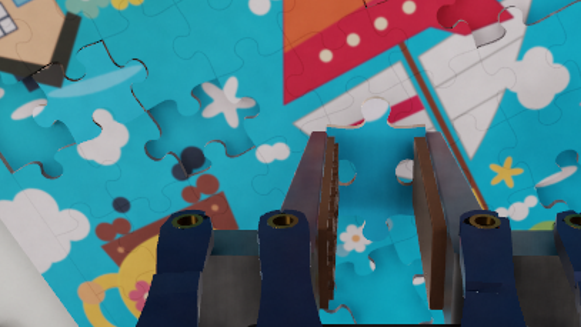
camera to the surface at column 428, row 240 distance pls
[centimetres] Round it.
The depth is 15cm.
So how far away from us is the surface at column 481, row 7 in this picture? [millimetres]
Roughly 226mm from the viewpoint.
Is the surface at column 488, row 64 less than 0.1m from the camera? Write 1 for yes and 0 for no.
0
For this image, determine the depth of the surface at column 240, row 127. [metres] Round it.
I'd say 0.25m.
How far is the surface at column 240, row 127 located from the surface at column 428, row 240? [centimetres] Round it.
About 11cm, straight-line.
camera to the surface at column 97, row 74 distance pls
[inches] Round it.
The camera is 10in from the surface at column 97, row 74.
